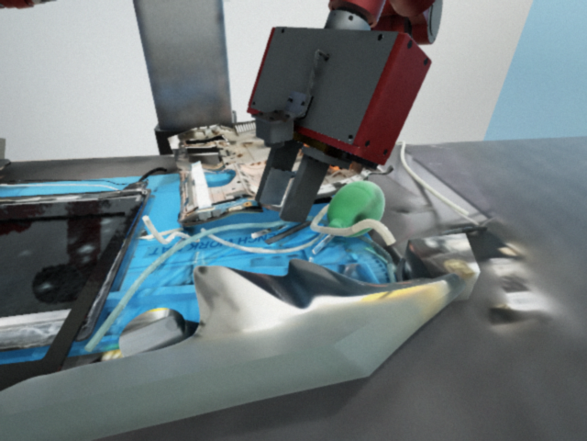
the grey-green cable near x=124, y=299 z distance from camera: 23.5 cm
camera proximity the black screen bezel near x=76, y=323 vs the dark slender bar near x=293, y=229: the black screen bezel
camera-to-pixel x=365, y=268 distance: 30.4 cm
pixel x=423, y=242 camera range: 29.8 cm
